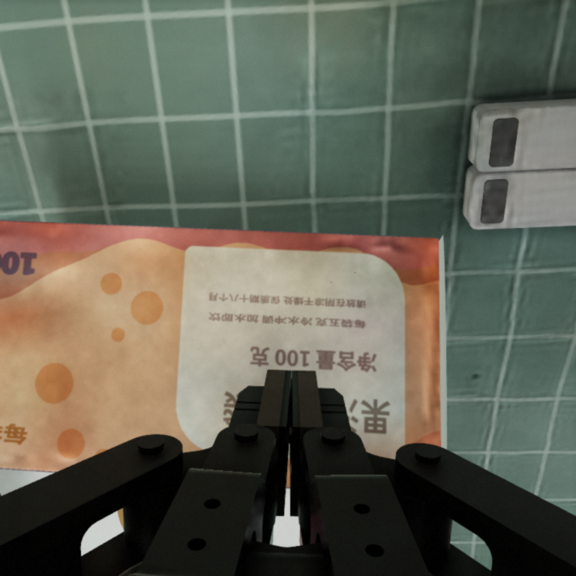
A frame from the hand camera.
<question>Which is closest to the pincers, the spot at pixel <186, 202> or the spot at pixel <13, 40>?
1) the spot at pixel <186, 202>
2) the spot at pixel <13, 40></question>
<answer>1)</answer>
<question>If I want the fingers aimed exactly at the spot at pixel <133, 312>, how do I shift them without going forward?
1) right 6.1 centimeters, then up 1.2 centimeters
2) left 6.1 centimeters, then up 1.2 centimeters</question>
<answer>2)</answer>
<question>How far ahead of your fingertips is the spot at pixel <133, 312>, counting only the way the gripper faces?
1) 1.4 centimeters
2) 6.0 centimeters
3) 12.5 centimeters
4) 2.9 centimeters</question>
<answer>2)</answer>
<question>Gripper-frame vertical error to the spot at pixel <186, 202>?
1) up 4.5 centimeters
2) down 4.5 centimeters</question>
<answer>1)</answer>
